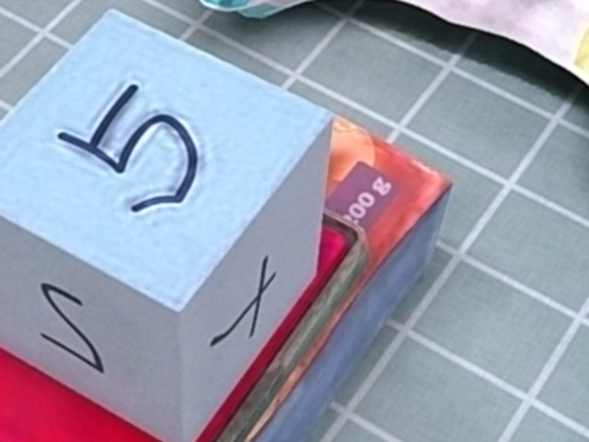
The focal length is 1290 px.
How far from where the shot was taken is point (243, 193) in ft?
0.995

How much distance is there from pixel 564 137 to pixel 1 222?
10.21 inches

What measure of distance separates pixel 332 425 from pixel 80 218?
14.8cm

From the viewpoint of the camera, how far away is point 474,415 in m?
0.419

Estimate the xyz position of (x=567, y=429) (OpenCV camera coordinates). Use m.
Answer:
(0.088, 0.067, 0.418)

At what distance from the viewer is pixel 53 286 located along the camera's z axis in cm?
30.9

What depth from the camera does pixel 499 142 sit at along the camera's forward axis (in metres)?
0.489

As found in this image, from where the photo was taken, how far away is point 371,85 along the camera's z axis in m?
0.502

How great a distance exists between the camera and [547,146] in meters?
0.489

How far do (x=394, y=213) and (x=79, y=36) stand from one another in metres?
0.172

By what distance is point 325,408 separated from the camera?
0.411 metres

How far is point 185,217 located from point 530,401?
172 mm

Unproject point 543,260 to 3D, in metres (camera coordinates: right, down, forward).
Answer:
(0.087, 0.014, 0.457)

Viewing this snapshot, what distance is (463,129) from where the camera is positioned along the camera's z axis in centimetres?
49.2
